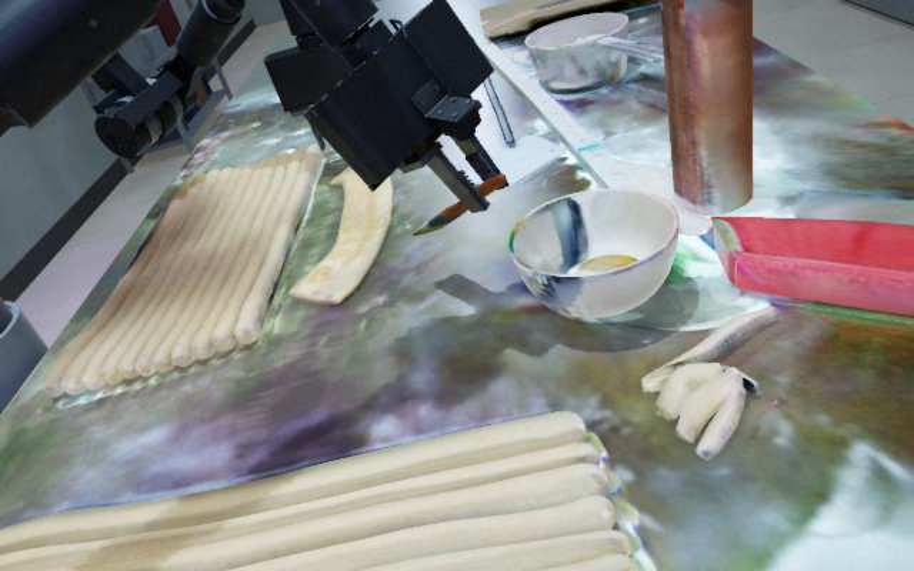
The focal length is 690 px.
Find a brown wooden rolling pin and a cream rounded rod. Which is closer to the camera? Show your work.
Brown wooden rolling pin: pixel (716, 112), depth ≈ 66.1 cm
Cream rounded rod: pixel (561, 457), depth ≈ 48.2 cm
Compare the depths: 48.2 < 66.1
Closer: cream rounded rod
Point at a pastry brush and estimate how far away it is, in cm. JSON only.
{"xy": [444, 214], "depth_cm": 64.3}
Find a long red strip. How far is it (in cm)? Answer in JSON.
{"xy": [853, 270], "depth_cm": 54.4}
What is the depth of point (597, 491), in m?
0.453
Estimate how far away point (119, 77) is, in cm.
103.8
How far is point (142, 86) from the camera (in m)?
1.059
